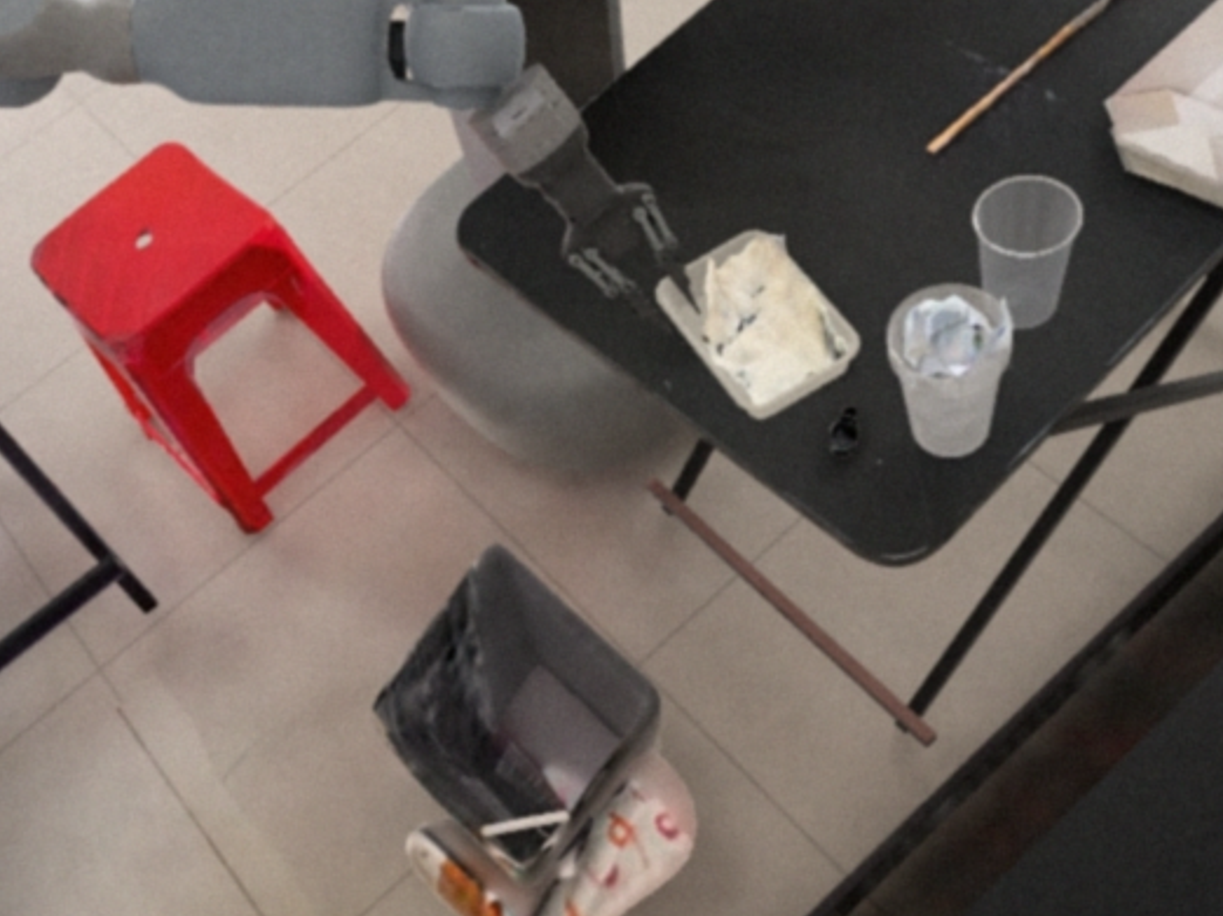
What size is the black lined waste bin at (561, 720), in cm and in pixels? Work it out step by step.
Actual size ≈ 41.5 cm
Edges: (403, 659), (653, 890)
Size in the image = √((653 − 403)² + (890 − 659)²) = 340 px
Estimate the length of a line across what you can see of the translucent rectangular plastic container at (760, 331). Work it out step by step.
Actual size ≈ 12.0 cm
Edges: (705, 361), (810, 283)
Size in the image = √((810 − 705)² + (361 − 283)²) = 131 px
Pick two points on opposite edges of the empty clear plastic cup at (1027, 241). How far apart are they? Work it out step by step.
Actual size ≈ 12.9 cm
Edges: (1027, 175), (1027, 327)
Size in the image = 327 − 175 = 152 px
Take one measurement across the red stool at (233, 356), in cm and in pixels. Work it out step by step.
Actual size ≈ 49.7 cm
Edges: (102, 190), (311, 454)
Size in the image = √((311 − 102)² + (454 − 190)²) = 337 px
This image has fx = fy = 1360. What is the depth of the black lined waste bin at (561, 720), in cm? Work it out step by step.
Depth = focal length × actual size ÷ size in the image = 1360 × 41.5 ÷ 340 = 166.0 cm
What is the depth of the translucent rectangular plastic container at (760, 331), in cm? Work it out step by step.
Depth = focal length × actual size ÷ size in the image = 1360 × 12.0 ÷ 131 = 124.6 cm
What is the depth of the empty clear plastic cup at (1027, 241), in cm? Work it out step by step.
Depth = focal length × actual size ÷ size in the image = 1360 × 12.9 ÷ 152 = 115.4 cm
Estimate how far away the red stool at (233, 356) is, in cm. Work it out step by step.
Depth = focal length × actual size ÷ size in the image = 1360 × 49.7 ÷ 337 = 200.6 cm
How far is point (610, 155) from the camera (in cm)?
138.7
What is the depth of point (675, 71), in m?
1.428
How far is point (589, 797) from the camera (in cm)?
155.2
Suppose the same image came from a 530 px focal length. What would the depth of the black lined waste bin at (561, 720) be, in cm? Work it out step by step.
Depth = focal length × actual size ÷ size in the image = 530 × 41.5 ÷ 340 = 64.7 cm
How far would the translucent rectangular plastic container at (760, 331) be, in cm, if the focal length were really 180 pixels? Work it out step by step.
Depth = focal length × actual size ÷ size in the image = 180 × 12.0 ÷ 131 = 16.5 cm
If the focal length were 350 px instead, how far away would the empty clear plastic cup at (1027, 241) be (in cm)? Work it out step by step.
Depth = focal length × actual size ÷ size in the image = 350 × 12.9 ÷ 152 = 29.7 cm
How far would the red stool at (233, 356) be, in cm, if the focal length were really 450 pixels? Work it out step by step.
Depth = focal length × actual size ÷ size in the image = 450 × 49.7 ÷ 337 = 66.4 cm
